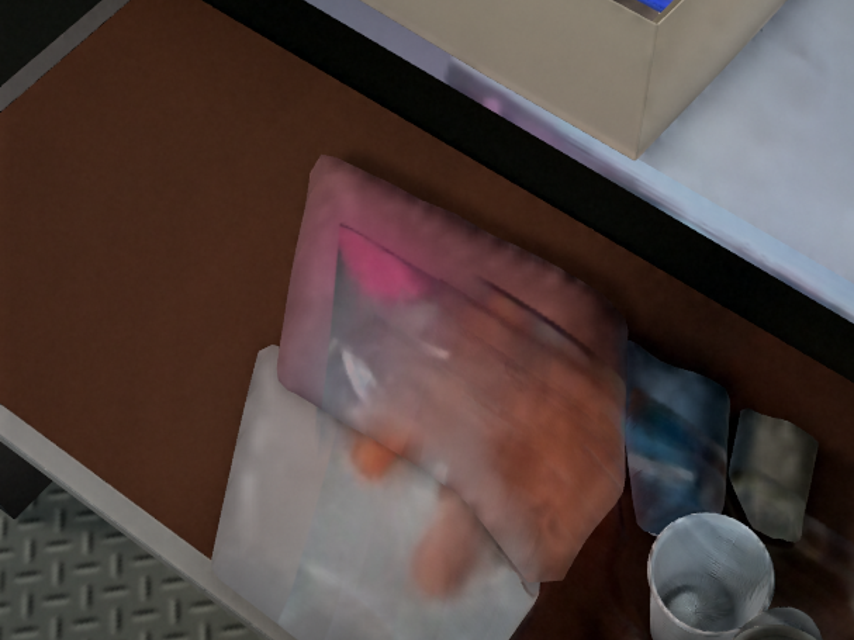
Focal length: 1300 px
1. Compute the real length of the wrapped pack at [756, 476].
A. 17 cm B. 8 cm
B. 8 cm
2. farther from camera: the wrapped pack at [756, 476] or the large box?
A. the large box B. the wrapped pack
B. the wrapped pack
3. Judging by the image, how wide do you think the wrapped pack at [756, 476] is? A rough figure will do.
5 cm
